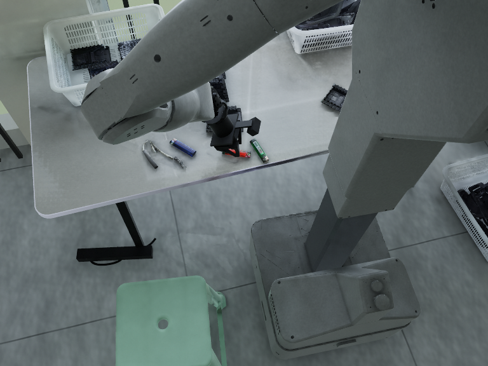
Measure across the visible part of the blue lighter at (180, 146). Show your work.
Actual size ≈ 8.7 cm
Endpoints: (170, 140), (194, 154)
Apparent size = √((194 − 170)² + (154 − 140)²) = 28 px
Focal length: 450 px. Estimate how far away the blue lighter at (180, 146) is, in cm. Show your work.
Distance = focal length × actual size ÷ apparent size = 450 × 8.7 ÷ 28 = 139.8 cm
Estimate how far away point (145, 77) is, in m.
0.636
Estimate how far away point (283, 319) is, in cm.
148.3
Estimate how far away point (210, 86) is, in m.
1.125
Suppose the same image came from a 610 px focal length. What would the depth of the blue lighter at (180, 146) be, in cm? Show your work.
Distance = focal length × actual size ÷ apparent size = 610 × 8.7 ÷ 28 = 189.5 cm
